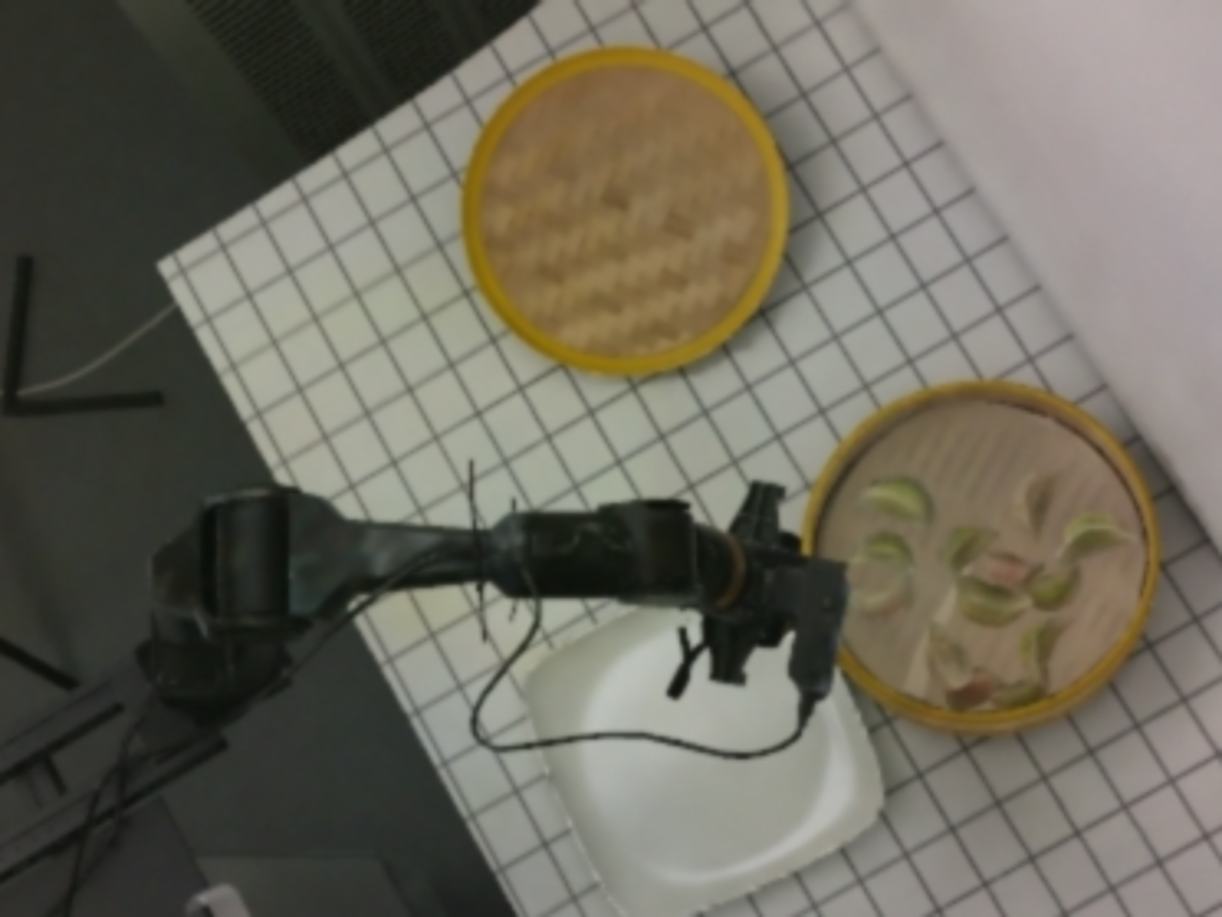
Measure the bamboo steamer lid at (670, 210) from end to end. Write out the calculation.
Real size ≈ 26.1 cm
Edge pixels: (460, 210), (788, 210)
Size in the image = 788 - 460 = 328 px
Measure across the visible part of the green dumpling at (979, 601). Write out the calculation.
Real size ≈ 5.1 cm
Edge pixels: (956, 594), (1021, 615)
Size in the image = √((1021 - 956)² + (615 - 594)²) = 68 px
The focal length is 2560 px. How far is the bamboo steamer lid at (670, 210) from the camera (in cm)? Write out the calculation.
Depth = focal length × real size / size in the image = 2560 × 26.1 / 328 = 203.7 cm
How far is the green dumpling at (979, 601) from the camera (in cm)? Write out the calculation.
Depth = focal length × real size / size in the image = 2560 × 5.1 / 68 = 192.0 cm
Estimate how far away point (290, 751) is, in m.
2.816
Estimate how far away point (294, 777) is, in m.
2.809
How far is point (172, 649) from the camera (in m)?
1.863
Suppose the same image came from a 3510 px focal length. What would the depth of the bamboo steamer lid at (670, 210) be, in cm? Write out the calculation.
Depth = focal length × real size / size in the image = 3510 × 26.1 / 328 = 279.3 cm
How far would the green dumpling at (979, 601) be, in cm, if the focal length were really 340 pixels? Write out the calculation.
Depth = focal length × real size / size in the image = 340 × 5.1 / 68 = 25.5 cm
